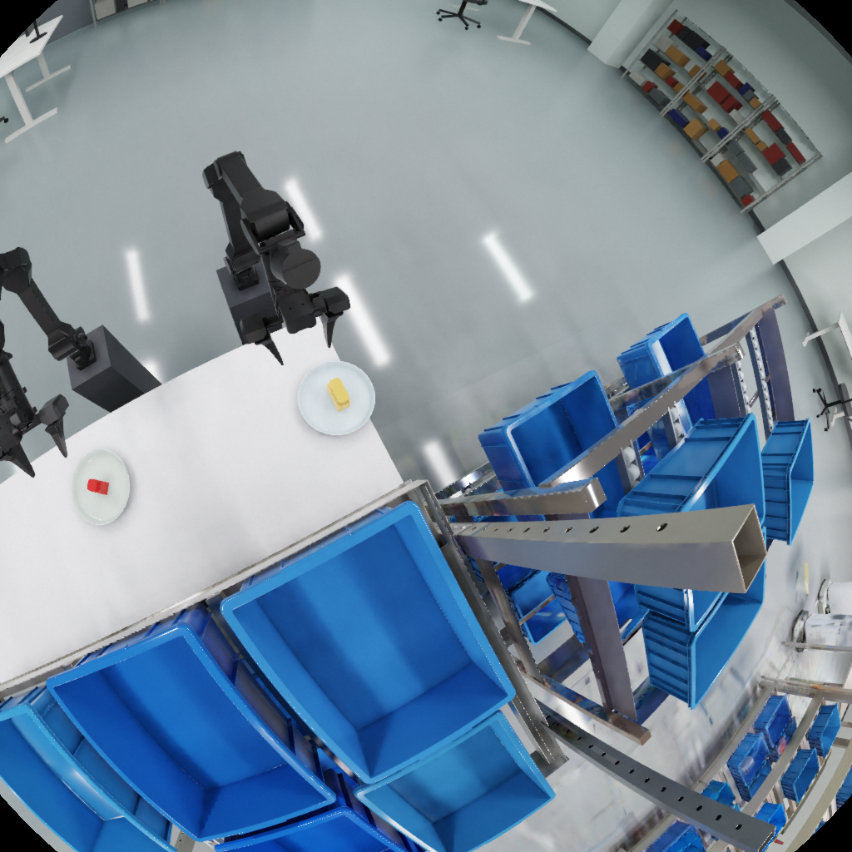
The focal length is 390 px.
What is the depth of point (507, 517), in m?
1.506
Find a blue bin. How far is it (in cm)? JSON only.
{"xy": [126, 693], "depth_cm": 51.3}
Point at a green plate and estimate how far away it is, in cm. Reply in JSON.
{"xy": [91, 504], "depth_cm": 67.6}
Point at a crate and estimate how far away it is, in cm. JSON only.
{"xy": [436, 786], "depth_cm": 71.5}
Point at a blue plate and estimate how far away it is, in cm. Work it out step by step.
Pixel: (311, 393)
Opposite edges: (297, 398), (375, 398)
Apparent size = 375 - 297 = 78 px
Physical size: about 18.4 cm
Distance = focal length * physical size / apparent size = 390 * 18.4 / 78 = 92.0 cm
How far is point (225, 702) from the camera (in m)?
0.592
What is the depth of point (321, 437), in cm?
88.2
